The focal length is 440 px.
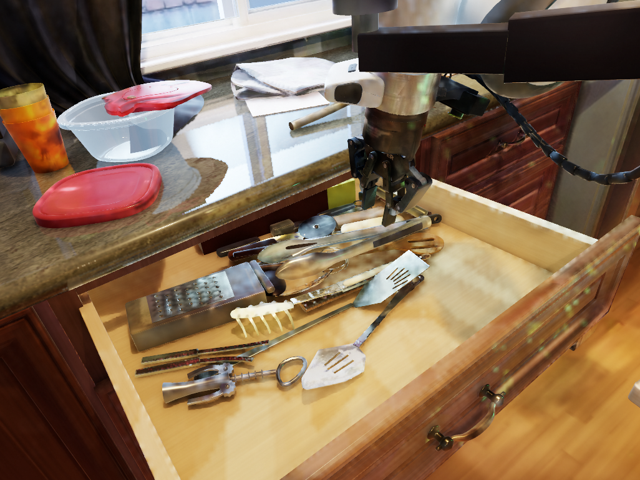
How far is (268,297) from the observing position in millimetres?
655

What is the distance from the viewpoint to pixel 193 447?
0.455 meters

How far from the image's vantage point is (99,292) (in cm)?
69.6

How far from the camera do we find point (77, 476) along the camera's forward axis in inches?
25.86

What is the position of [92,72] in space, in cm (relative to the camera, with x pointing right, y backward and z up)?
(-44.6, -85.9, 32.7)

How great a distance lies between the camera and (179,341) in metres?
0.590

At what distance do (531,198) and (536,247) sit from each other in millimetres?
590

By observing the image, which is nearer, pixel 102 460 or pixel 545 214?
pixel 102 460

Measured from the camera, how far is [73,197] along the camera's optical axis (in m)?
0.604

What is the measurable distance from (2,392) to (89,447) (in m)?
0.168

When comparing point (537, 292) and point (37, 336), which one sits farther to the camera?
point (37, 336)

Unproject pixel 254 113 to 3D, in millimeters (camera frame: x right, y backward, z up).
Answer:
(-131, -881, 250)

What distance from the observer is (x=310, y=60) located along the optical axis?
1107 millimetres

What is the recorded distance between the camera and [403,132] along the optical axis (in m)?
0.522

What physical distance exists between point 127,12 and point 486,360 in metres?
0.953

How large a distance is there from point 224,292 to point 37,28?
62.5 centimetres

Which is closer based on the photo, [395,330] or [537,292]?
[537,292]
